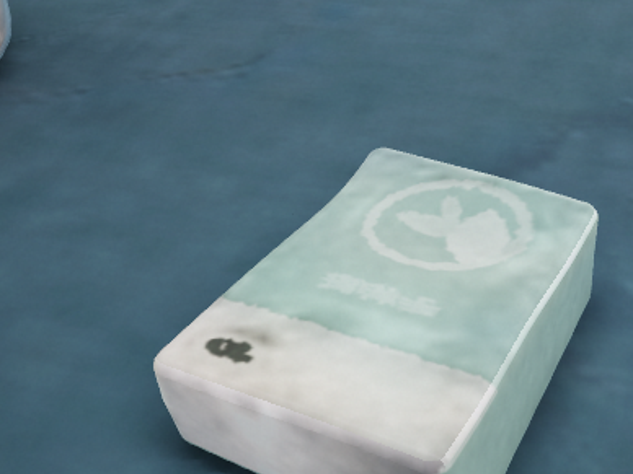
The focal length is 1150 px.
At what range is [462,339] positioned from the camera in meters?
0.179

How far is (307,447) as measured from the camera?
17.2 centimetres

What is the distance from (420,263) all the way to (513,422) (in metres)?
0.031

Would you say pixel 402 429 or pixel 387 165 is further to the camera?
pixel 387 165

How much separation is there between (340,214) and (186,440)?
0.160 ft

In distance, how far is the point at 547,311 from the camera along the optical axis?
0.189m

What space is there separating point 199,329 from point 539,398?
0.193 ft

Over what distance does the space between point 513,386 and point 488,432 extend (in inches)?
0.42

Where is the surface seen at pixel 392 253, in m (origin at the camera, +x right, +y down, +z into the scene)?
(0.013, 0.003, 0.198)

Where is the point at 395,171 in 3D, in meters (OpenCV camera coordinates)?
(0.015, -0.012, 0.218)

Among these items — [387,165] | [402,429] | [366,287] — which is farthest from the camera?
[387,165]

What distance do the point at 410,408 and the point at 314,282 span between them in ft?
0.110

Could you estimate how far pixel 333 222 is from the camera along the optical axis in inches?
8.11

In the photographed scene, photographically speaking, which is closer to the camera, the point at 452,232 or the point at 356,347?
the point at 356,347

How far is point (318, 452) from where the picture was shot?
17.1 cm

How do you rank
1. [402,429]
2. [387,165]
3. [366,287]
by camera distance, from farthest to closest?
[387,165] → [366,287] → [402,429]

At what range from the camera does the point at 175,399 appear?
18.2cm

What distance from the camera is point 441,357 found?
0.176 metres

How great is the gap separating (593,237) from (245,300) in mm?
65

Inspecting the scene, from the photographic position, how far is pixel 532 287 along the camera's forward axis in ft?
0.617

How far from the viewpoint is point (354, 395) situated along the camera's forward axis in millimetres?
170

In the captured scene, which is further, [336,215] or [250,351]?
[336,215]

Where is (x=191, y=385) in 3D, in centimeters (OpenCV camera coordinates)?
(-1.9, 2.3, 17.7)
